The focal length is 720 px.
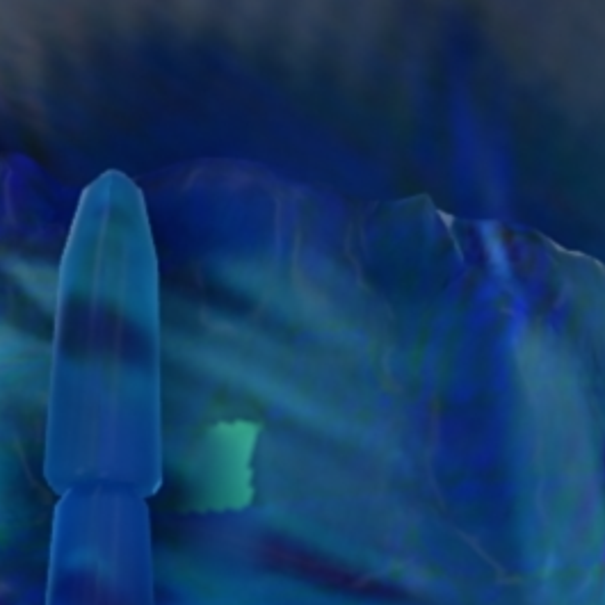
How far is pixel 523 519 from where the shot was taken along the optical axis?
0.307 ft

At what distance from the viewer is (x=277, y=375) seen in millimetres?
107

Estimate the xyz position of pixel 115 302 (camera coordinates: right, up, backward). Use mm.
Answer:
(-23, 0, -89)

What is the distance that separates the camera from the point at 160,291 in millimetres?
114

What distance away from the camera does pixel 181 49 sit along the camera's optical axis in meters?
0.100

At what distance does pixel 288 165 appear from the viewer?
113mm

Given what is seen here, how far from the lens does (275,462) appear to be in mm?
100

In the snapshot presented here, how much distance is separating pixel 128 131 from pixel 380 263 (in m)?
0.045

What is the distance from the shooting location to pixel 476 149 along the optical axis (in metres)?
0.106

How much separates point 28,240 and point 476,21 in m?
0.078

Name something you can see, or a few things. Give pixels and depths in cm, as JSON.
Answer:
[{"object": "blue pen", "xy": [87, 402], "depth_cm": 8.2}]

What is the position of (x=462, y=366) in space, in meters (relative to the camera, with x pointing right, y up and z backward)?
(0.023, -0.009, -0.104)

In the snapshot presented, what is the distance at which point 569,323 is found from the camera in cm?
10.2

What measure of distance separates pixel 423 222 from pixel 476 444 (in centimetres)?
3.3

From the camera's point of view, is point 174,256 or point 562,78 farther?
point 174,256

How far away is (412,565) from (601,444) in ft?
0.105
